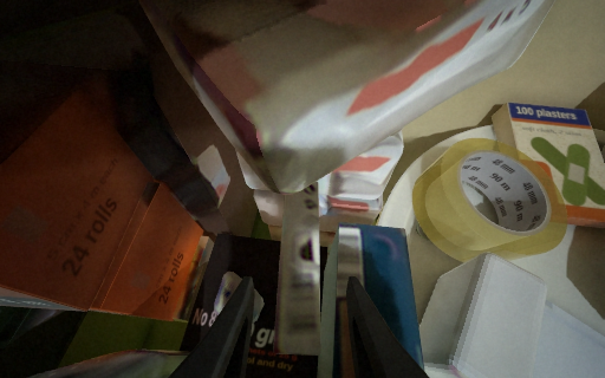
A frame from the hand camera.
The remaining forward travel before the fingers are even with the spot at pixel 550,145 is 0.176m.
The orange box at 134,281 sits 0.118m from the gripper's fingertips.
The approach-axis offset between the TCP and the yellow tape roll at 529,213 is 0.100m.
The gripper's remaining advance to be level with the spot at pixel 31,320 is 0.021m.
The side offset from the fingertips to the yellow tape roll at 529,213 works out to 0.201m right.
From the fingertips, the distance to the spot at pixel 17,221 comes to 0.114m.
